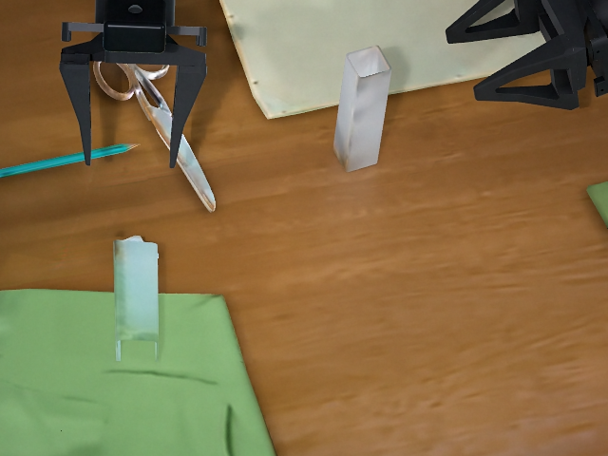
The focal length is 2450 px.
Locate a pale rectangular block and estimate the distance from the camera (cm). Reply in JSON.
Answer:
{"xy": [134, 288], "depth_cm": 174.1}

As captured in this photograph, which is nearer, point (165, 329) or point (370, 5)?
point (165, 329)

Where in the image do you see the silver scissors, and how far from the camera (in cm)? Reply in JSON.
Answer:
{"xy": [157, 118], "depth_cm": 188.4}

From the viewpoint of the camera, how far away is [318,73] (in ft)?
6.331

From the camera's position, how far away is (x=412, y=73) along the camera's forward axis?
76.29 inches

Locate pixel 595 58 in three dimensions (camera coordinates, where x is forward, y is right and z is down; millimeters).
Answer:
(1803, 215, -125)

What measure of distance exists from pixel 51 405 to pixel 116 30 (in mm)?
268

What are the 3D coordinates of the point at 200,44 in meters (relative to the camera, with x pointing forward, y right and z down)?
(1.722, -0.073, -0.129)

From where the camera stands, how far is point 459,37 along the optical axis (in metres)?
1.863

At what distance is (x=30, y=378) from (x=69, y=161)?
207 millimetres

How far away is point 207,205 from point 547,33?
0.291 meters

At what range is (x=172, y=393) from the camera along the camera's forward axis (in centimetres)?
171.7

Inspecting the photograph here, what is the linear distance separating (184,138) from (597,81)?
0.316m

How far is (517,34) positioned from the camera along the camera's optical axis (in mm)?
1886

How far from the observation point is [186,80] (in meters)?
1.723

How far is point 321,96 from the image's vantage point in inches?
75.39

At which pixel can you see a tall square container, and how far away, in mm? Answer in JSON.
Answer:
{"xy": [367, 81], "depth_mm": 1797}

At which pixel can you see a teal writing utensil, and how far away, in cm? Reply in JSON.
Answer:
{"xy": [21, 169], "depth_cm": 184.2}

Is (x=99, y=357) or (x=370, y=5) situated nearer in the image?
(x=99, y=357)

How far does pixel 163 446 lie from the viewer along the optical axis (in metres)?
1.688
